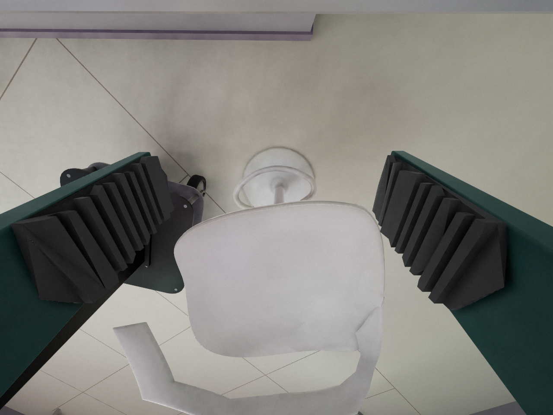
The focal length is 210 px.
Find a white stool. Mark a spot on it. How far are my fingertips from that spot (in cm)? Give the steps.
Where the fingertips would meet: at (269, 183), depth ≈ 7.9 cm
White stool: at (327, 266), depth ≈ 41.3 cm
Forward = object depth - fingertip depth = 41.3 - 7.9 = 33.4 cm
Right of the fingertips ≈ 10.5 cm
Down from the fingertips ≈ 12.7 cm
Straight-line distance = √(forward² + right² + down²) = √(33.4² + 10.5² + 12.7²) = 37.2 cm
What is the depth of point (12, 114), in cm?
99.8
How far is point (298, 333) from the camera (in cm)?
49.6
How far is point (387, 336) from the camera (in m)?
1.53
